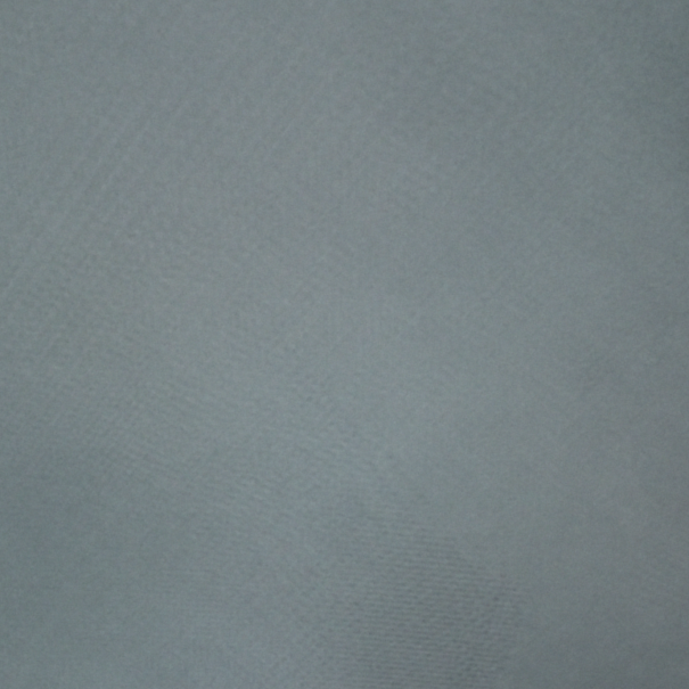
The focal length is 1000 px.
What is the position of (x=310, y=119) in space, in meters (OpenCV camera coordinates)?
(-0.007, -0.048, 0.216)

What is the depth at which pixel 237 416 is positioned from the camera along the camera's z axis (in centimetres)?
24.5

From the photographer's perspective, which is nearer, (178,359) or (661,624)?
(178,359)

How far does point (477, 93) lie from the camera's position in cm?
21.4

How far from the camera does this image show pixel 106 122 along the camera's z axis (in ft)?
0.707

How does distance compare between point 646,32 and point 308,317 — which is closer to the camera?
point 646,32

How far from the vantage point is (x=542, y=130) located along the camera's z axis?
0.712 ft

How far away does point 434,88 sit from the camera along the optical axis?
21.3 cm

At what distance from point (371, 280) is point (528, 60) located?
0.193 feet

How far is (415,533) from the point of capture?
260 mm

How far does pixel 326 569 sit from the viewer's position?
264 mm

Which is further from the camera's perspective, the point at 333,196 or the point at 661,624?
the point at 661,624

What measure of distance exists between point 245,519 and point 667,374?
0.367 feet

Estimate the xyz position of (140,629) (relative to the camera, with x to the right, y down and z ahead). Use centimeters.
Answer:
(-5.6, 7.8, 27.2)

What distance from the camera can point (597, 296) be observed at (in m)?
0.233

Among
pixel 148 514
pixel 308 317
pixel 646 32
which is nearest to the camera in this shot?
pixel 646 32

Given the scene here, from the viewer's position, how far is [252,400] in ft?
0.798

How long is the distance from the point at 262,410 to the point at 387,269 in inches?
1.86

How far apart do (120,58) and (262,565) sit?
132mm

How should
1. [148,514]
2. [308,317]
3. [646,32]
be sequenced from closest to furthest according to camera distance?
[646,32], [308,317], [148,514]

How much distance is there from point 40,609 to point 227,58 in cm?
15.5

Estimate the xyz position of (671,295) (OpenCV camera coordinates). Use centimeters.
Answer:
(7.6, -1.1, 23.3)
